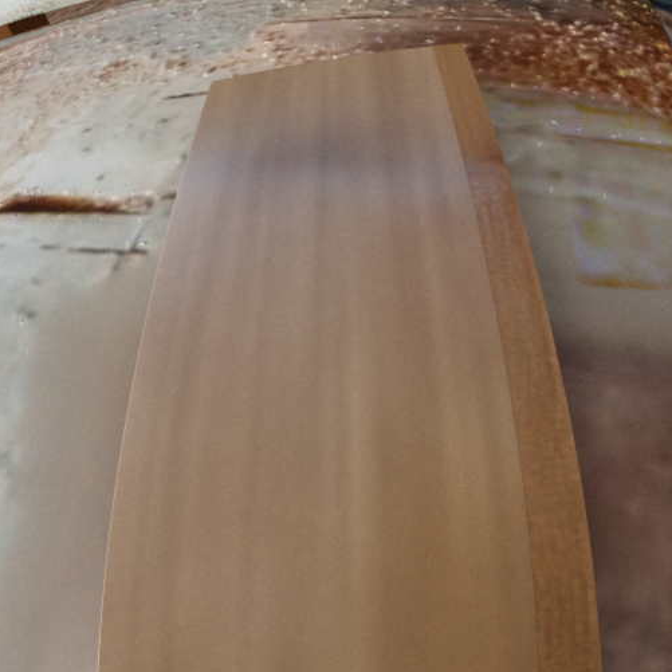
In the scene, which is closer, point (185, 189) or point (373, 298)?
point (373, 298)

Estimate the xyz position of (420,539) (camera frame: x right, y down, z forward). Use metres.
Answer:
(0.013, 0.031, 0.076)

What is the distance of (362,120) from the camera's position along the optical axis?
0.13 m

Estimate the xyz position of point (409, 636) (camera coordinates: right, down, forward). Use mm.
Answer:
(11, 44, 69)

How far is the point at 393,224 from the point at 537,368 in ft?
0.14

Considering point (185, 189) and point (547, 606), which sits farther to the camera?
point (185, 189)

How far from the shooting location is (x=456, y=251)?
0.334 feet

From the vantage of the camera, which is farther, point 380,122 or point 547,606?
point 380,122

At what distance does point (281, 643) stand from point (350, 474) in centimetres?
2.9

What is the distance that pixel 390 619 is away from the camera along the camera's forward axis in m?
0.07

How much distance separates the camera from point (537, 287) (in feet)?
0.31

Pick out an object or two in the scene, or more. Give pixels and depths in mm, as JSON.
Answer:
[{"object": "light brown wood plank", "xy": [326, 226], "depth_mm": 111}]

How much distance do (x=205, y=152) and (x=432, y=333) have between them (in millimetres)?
81

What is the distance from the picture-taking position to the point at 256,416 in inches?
3.61

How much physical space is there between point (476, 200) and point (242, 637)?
3.71 inches

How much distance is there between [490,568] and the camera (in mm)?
72

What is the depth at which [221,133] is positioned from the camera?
136mm

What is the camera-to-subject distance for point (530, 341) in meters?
0.09
